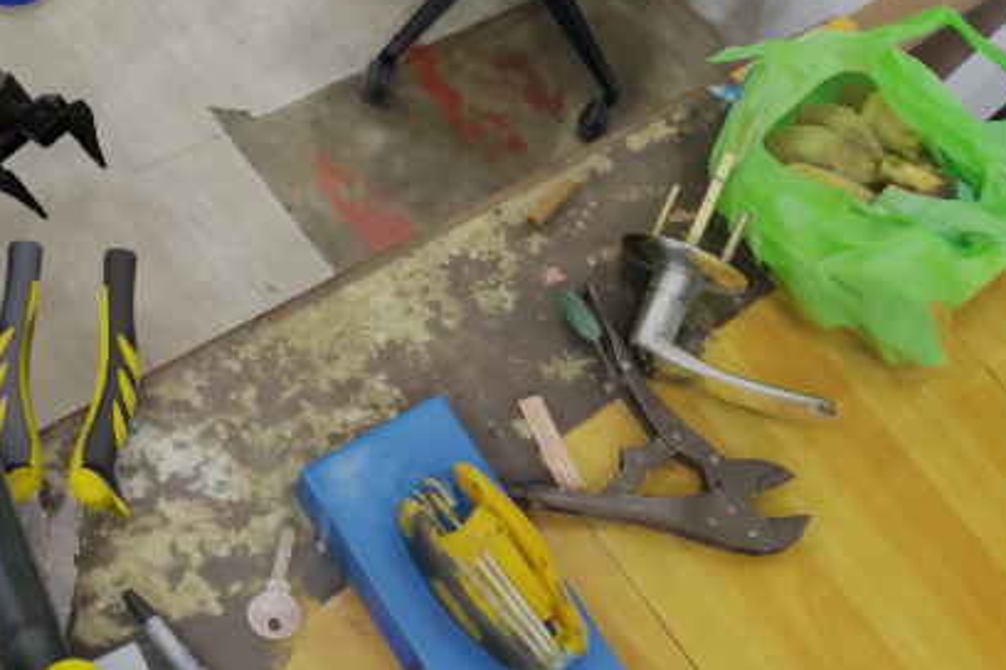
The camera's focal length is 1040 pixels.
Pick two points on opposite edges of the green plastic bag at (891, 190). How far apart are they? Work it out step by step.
Real size ≈ 20.6 cm
Opposite edges: (861, 32), (926, 366)
Size in pixels = √((926 − 861)² + (366 − 32)²) = 340 px
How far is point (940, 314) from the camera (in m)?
0.570
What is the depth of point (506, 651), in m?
0.435
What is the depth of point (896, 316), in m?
0.575
